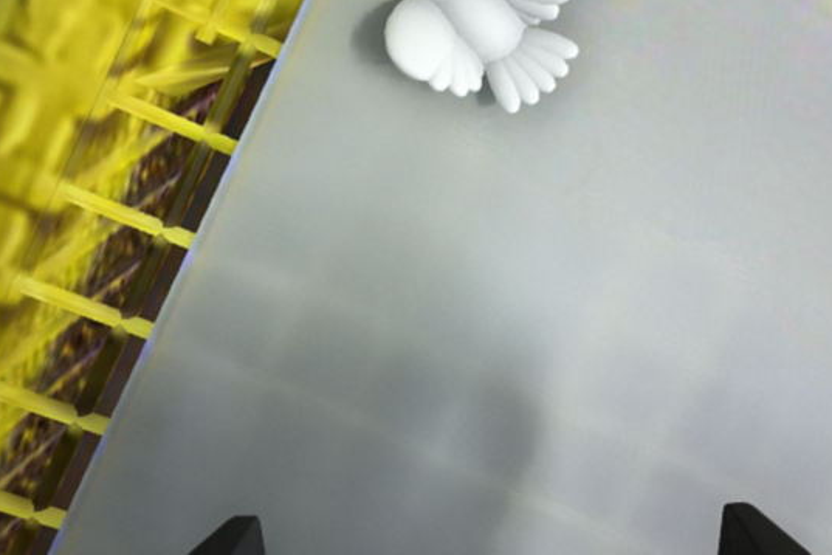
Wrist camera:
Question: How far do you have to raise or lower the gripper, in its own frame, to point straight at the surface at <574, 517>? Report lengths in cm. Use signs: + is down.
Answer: 2.6

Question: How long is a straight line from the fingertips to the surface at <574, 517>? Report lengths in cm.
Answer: 4.4

